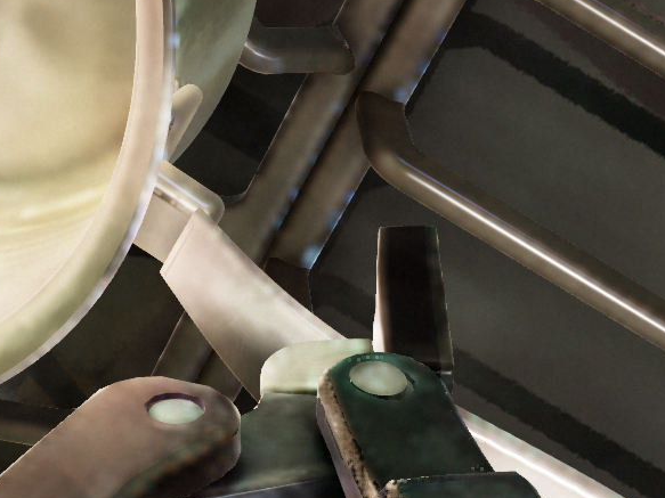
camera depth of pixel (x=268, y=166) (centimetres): 36.8
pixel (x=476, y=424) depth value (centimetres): 23.9
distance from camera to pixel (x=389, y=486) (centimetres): 10.3
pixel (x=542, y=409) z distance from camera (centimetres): 42.1
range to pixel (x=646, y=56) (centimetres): 30.0
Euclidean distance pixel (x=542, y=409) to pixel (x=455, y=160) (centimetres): 8.3
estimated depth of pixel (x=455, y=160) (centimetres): 39.7
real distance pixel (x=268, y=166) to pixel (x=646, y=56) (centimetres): 11.0
